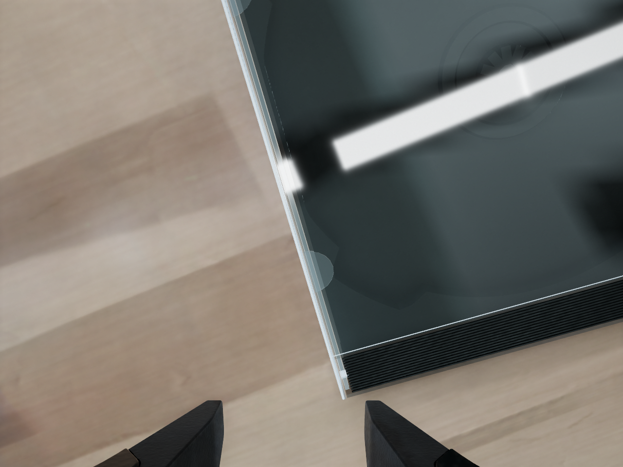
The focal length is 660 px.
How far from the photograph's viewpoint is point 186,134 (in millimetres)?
167

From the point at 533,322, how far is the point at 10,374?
0.15 meters

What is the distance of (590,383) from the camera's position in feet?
0.69

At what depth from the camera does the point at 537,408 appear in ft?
0.69

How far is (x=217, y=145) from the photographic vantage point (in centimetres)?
16.9

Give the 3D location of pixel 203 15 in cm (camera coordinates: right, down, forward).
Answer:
(-2.6, -5.2, 15.7)

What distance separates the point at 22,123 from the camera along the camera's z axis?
0.533 feet

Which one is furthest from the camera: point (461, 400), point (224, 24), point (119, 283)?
point (461, 400)

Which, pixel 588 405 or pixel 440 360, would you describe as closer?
pixel 440 360

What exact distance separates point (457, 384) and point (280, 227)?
0.08 metres

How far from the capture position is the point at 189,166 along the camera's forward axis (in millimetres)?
170

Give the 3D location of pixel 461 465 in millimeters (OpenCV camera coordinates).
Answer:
(25, 39, 110)

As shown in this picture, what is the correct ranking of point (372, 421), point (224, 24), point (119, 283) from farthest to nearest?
1. point (119, 283)
2. point (224, 24)
3. point (372, 421)

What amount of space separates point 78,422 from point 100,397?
12 millimetres

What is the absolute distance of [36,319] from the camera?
0.18m

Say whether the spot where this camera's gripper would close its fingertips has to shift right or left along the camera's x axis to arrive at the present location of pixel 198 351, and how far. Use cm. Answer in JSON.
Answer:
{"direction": "left", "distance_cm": 2.9}

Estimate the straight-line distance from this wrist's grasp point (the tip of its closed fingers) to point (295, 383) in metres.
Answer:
0.04

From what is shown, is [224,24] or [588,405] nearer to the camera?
[224,24]

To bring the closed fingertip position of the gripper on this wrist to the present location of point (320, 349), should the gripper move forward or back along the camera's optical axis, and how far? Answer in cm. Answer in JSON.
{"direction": "forward", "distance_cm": 4.0}

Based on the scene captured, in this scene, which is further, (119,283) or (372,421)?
(119,283)

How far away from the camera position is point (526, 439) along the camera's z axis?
0.21m

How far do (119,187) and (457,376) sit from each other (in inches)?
4.54

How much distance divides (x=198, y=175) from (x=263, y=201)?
0.060 ft

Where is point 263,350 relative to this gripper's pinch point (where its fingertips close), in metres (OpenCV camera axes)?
(-0.010, -0.007, 0.039)

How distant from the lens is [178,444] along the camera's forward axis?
4.79 inches

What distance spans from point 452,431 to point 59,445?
4.83 inches

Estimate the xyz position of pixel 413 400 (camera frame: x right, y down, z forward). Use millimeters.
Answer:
(32, 52, 205)
